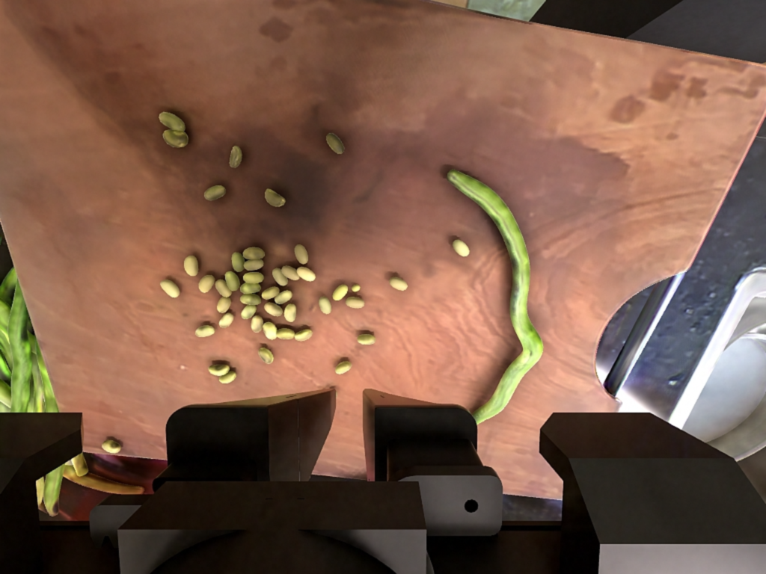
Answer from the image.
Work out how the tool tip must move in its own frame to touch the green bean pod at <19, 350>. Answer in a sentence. Move 229 mm left, 12 mm up and 43 mm forward.
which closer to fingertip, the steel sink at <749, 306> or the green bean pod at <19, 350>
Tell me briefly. The nearer one: the green bean pod.
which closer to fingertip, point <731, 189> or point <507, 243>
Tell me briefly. The nearer one: point <507, 243>.
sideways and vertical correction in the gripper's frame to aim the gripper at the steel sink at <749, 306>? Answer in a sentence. The in-plane displacement from the gripper axis to the steel sink at <749, 306> amounts to 300 mm right and 38 mm up.
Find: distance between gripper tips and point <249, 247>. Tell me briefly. Looks like 103 mm.
